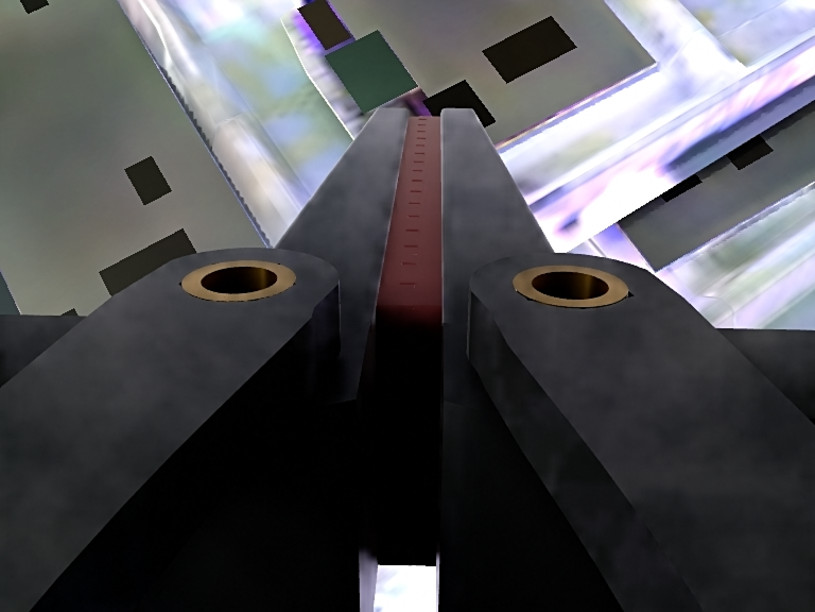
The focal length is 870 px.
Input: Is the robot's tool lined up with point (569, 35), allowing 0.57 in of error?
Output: No.
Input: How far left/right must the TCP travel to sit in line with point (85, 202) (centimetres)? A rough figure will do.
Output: 6 cm to the left.
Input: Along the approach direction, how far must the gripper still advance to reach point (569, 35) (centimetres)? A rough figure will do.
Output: 5 cm.
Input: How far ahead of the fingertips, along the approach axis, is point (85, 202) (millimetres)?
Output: 21 mm.
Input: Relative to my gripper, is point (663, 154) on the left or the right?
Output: Right.
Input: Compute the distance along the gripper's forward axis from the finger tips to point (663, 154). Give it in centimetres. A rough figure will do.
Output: 3 cm.
